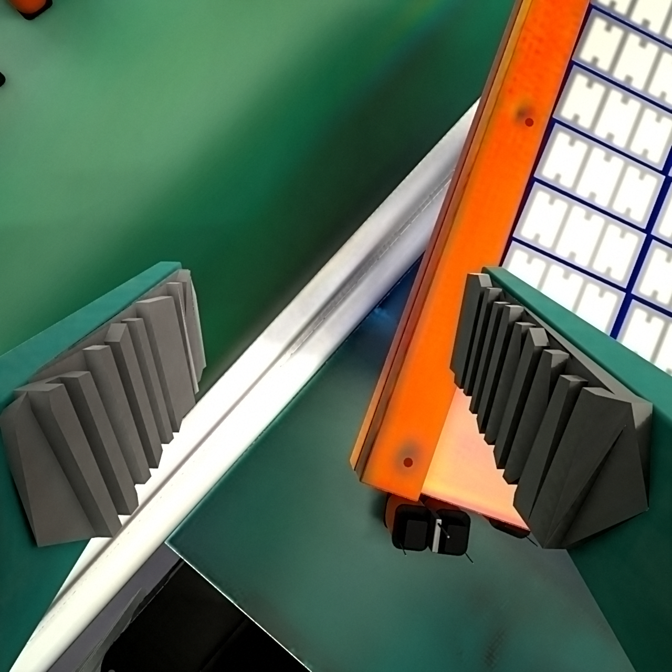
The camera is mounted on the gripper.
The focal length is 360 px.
fingertip distance (the point at (466, 233)):
0.064 metres
in-plane offset from the tool axis to the point at (407, 605):
0.055 metres to the right; 0.275 metres down
the point at (165, 148) offset from fingertips:
0.129 metres to the left; 0.030 metres up; 0.242 metres forward
TCP to the point at (407, 605) along tool axis:
0.075 metres
